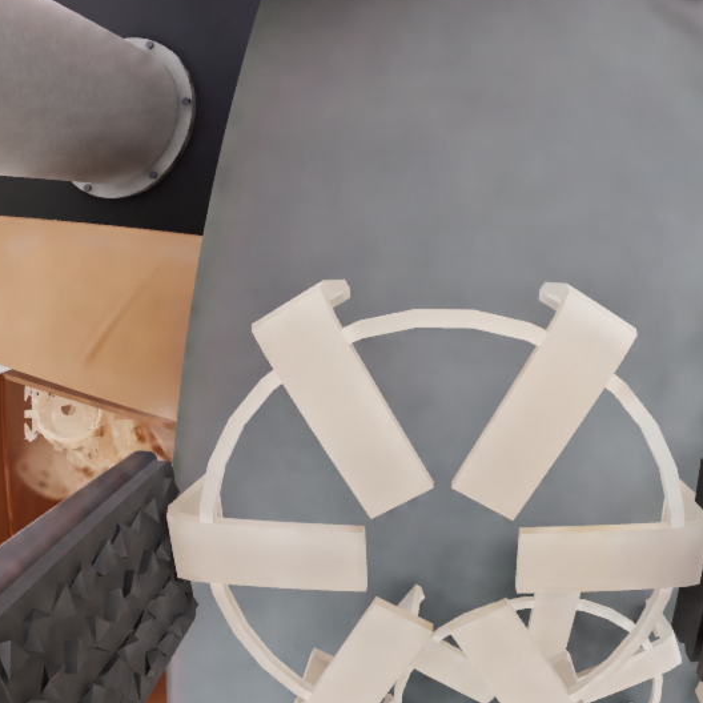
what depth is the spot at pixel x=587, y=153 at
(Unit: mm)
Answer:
It's roughly 97 millimeters from the lens.
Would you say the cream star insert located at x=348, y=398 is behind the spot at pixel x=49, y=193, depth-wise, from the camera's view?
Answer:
nope
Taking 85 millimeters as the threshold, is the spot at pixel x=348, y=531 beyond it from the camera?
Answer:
nope
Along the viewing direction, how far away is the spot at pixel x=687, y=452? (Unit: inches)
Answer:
That's 4.1 inches.
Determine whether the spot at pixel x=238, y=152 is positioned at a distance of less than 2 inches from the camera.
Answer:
nope
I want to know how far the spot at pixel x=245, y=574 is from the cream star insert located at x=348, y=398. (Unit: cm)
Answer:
About 2.4 centimeters.
